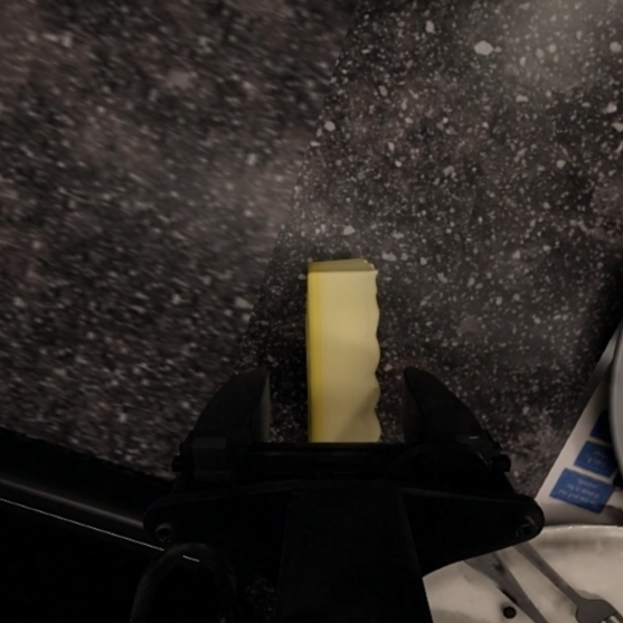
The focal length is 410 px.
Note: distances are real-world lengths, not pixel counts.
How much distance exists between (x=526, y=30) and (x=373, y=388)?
0.18 metres

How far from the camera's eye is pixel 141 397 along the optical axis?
0.23 m

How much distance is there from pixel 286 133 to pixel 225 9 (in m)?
0.06

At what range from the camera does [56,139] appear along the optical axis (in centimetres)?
21.0

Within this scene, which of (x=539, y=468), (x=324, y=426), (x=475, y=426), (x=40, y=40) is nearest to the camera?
(x=475, y=426)

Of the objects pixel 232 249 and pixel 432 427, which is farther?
pixel 232 249

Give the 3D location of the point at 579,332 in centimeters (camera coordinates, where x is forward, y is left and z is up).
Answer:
(21.7, -14.8, -1.2)

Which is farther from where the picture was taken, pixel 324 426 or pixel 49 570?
pixel 49 570

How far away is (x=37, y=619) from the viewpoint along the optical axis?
221 mm

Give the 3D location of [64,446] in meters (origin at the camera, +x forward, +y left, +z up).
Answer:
(0.241, 0.144, -0.079)

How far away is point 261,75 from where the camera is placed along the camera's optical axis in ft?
0.66

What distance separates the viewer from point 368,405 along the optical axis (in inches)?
6.75

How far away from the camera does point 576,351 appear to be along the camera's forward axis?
0.22 meters

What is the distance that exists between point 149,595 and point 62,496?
178 mm

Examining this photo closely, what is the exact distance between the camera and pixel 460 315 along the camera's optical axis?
0.716 feet

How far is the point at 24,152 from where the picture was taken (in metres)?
0.21

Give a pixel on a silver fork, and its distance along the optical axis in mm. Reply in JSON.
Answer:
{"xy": [585, 609], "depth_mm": 236}

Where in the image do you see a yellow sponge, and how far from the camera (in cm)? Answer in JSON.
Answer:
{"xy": [329, 384], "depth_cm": 17.0}

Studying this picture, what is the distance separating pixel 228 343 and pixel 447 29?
19.1 centimetres
